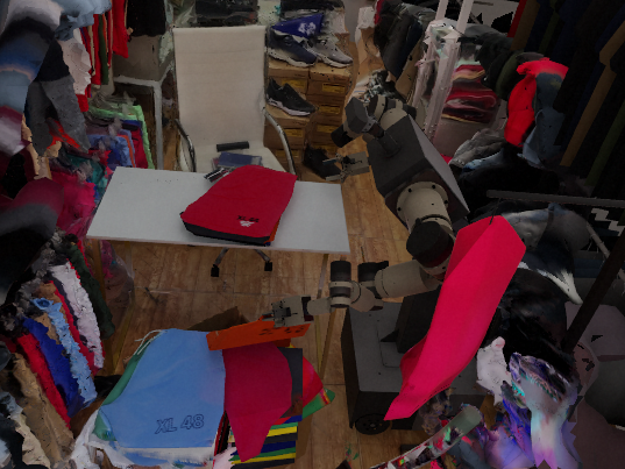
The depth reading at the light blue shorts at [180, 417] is 1.65 m.
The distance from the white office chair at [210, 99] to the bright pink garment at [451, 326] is 1.94 m.
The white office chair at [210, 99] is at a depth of 2.84 m.
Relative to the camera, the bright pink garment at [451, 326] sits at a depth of 1.31 m.
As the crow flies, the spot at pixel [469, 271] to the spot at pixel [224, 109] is 1.98 m.
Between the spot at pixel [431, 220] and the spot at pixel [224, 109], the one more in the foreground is the spot at pixel [431, 220].
